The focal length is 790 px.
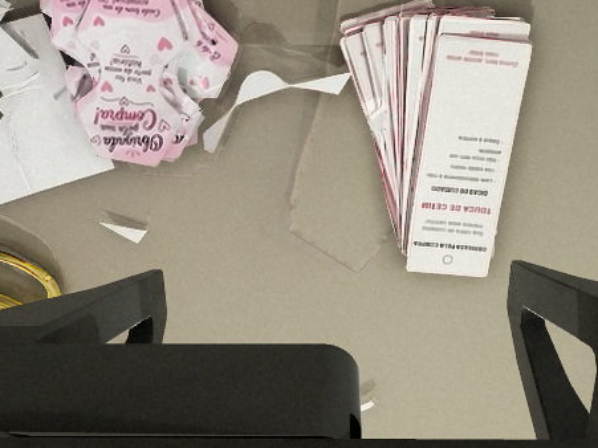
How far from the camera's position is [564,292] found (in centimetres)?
15.6

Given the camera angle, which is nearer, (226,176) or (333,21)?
(333,21)

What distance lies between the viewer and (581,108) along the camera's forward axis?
0.37 meters

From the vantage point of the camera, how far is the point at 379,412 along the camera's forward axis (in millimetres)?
456

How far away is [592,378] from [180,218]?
24.6 cm

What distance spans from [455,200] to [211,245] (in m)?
0.13

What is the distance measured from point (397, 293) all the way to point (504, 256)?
6.0 cm

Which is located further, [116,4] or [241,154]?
[241,154]

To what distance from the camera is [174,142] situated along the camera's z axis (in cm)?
37.5

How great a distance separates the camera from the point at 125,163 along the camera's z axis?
39.6 centimetres

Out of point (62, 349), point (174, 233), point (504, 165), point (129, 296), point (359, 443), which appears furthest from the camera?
point (174, 233)

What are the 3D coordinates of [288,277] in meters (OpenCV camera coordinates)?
(-0.006, 0.029, 0.420)

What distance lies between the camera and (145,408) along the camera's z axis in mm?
115

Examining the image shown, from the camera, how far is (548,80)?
366mm

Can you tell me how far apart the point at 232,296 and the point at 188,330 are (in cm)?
3.4

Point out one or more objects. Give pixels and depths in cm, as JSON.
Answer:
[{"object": "care card", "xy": [485, 80], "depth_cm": 35.8}]

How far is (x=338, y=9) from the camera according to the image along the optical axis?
1.173 ft

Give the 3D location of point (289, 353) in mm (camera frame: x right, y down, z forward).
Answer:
(-1, 20, 122)
